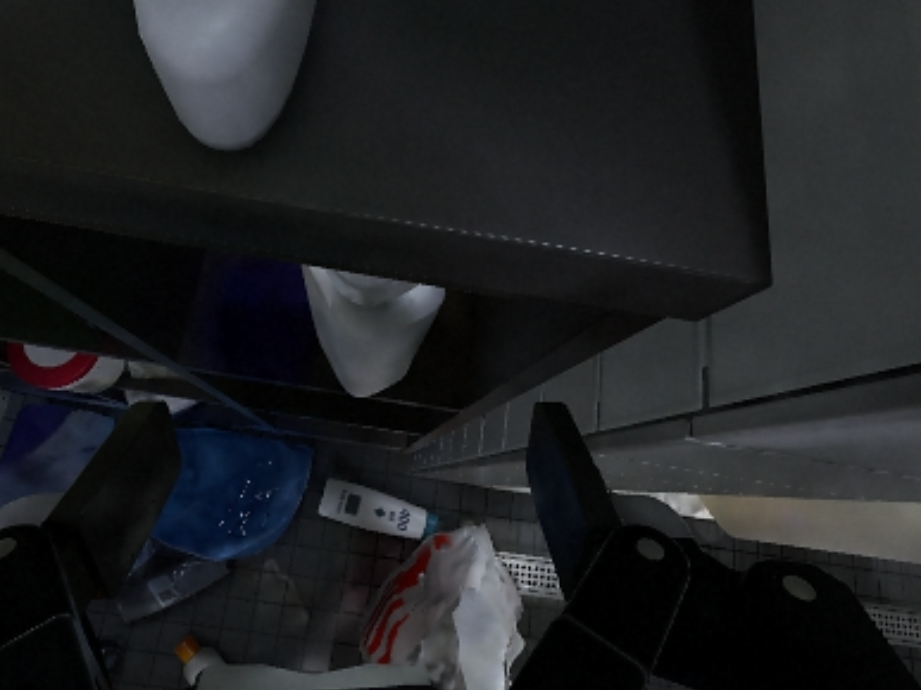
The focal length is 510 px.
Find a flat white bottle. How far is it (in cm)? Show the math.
Pixel: (367, 503)
Edges: (324, 494), (435, 531)
Span in the image = √((435 - 324)² + (531 - 494)²) = 117 px
Actual span ≈ 21.8 cm
Distance from the camera = focal length · actual span / span in the image = 510 · 21.8 / 117 = 95.0 cm
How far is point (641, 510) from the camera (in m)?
0.09
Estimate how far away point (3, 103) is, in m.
0.13
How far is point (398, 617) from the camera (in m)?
0.76
